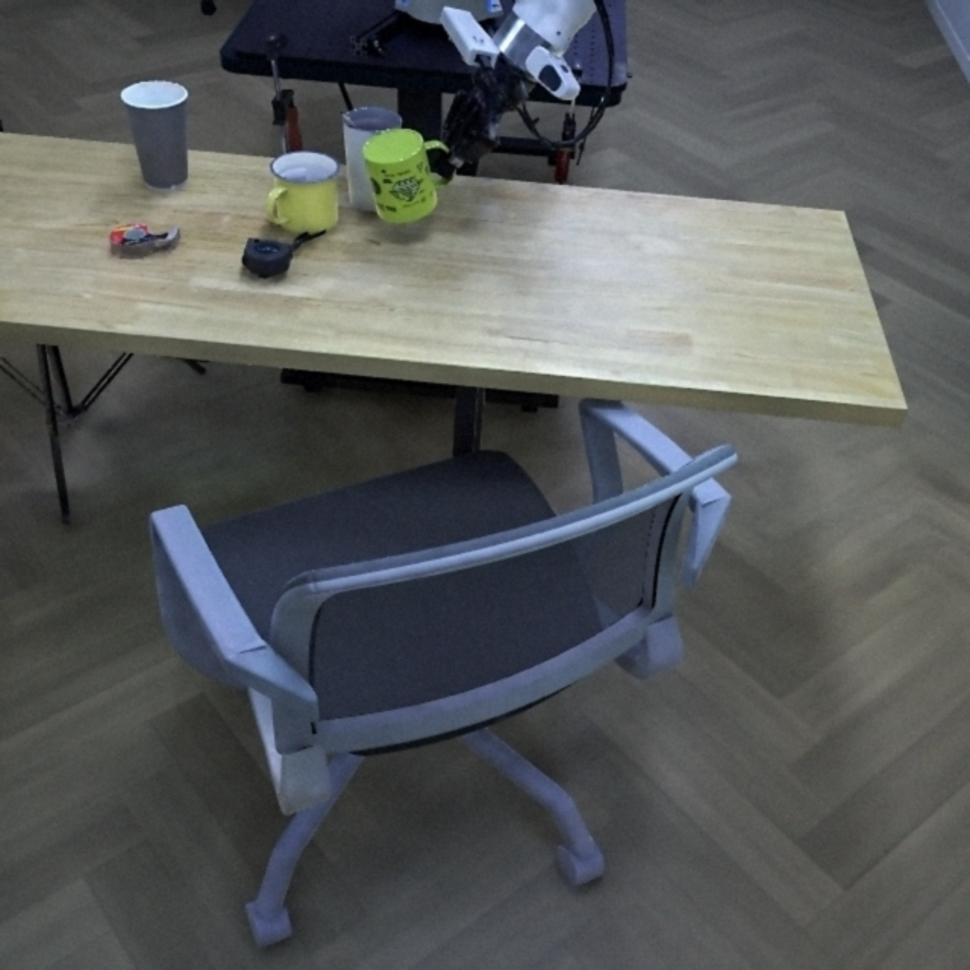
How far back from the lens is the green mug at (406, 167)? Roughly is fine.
The green mug at (406, 167) sits about 5 feet away.
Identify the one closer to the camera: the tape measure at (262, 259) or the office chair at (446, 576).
The office chair sits closer.
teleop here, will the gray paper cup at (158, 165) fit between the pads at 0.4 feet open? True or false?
True
